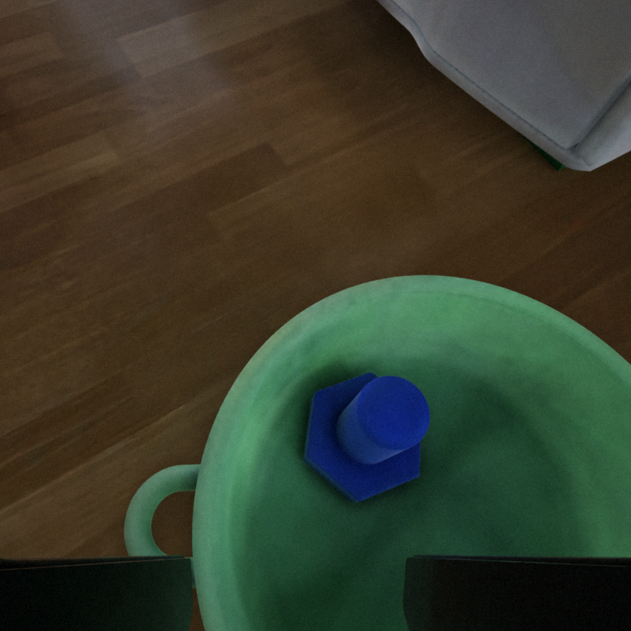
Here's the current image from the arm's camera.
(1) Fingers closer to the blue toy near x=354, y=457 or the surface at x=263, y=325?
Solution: the blue toy near x=354, y=457
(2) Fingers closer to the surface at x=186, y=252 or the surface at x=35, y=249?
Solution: the surface at x=186, y=252
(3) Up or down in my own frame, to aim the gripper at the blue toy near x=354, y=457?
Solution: down
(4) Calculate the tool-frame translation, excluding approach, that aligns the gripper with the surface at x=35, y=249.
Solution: 12.2 cm left; 4.0 cm up
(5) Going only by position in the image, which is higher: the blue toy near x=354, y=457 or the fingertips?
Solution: the blue toy near x=354, y=457
